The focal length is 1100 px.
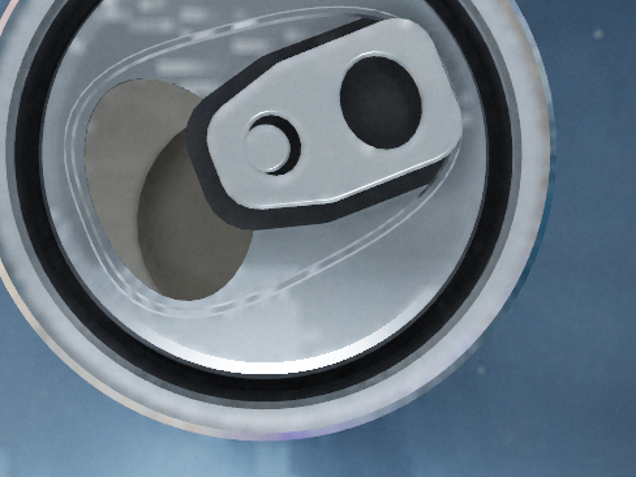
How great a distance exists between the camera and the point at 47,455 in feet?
0.736

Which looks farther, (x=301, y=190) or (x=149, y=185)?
(x=149, y=185)

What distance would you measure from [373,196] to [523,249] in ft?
0.047

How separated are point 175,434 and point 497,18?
148mm

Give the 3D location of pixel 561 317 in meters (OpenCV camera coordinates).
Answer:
(0.051, 0.017, 0.232)

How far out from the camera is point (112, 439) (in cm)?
22.5

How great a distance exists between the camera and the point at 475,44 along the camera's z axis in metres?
0.103

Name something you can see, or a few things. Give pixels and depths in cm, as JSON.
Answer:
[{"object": "silver can", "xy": [211, 248], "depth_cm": 21.7}]

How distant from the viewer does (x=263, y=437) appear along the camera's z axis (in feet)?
0.309

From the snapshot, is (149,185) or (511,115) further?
(149,185)

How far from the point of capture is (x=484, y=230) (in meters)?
0.103

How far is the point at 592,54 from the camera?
0.235 metres

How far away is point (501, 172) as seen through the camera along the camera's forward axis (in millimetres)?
103

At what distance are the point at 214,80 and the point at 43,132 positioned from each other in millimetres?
16

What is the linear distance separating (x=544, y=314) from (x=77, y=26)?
153 mm

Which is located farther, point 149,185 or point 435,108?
point 149,185

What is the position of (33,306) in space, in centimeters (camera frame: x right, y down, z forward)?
(-2.4, 0.6, 9.3)

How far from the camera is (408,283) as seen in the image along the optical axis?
0.328 feet
